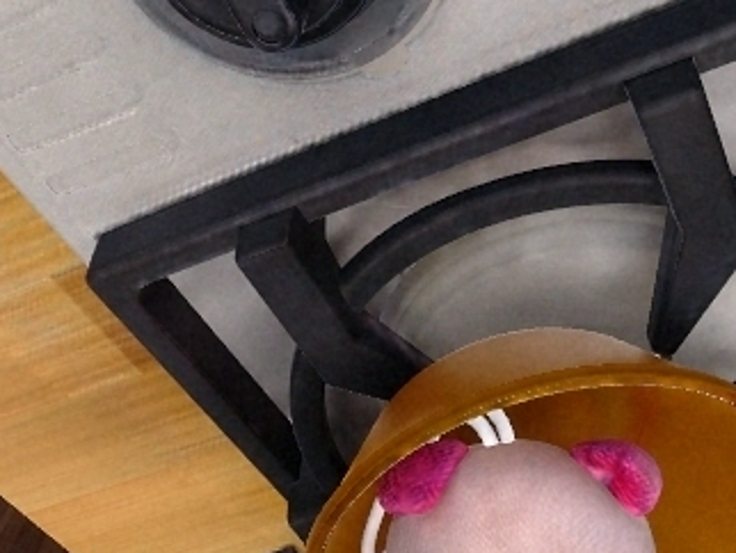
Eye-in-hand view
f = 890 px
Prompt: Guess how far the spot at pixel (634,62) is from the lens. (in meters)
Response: About 0.122 meters.

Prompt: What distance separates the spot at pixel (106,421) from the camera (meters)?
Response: Around 0.215 meters.

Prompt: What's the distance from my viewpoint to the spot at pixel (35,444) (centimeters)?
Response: 22.3 centimeters.

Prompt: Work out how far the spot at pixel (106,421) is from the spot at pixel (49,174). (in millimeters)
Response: Roughly 78 millimeters.

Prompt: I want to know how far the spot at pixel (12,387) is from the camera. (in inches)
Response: About 8.3 inches.

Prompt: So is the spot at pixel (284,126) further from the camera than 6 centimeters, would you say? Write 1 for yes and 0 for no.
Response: 1

